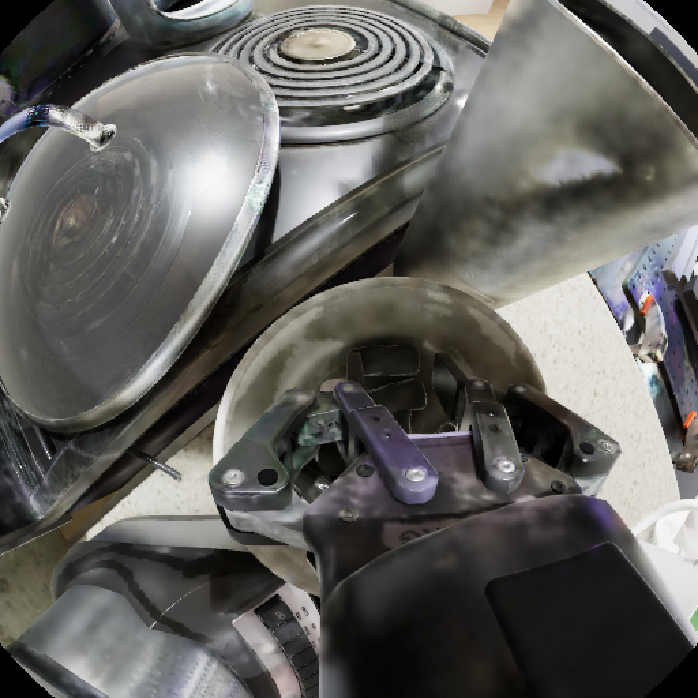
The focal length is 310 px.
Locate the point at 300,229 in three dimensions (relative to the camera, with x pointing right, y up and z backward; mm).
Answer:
(-26, 65, -161)

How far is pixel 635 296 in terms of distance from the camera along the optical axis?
0.282 meters

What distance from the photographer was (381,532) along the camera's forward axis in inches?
2.53

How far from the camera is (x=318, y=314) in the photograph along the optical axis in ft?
0.460

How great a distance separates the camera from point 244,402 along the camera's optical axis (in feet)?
0.456

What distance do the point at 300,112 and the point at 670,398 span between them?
57.8 centimetres

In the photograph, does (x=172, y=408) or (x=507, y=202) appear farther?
(x=172, y=408)

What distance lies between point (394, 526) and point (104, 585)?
0.165 meters

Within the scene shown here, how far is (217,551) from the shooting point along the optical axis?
0.136 meters

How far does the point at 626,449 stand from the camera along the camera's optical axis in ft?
0.693

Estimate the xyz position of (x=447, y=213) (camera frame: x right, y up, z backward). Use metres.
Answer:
(0.036, 0.049, -0.103)

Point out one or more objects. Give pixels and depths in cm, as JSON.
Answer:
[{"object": "pan lid", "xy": [168, 162], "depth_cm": 12.4}]

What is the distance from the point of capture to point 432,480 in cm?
7.1

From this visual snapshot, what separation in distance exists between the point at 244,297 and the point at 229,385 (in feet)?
0.153

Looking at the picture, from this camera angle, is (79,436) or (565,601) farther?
(79,436)

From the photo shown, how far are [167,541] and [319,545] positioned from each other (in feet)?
0.516

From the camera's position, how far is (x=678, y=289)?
0.282 meters

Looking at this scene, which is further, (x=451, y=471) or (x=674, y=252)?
(x=674, y=252)
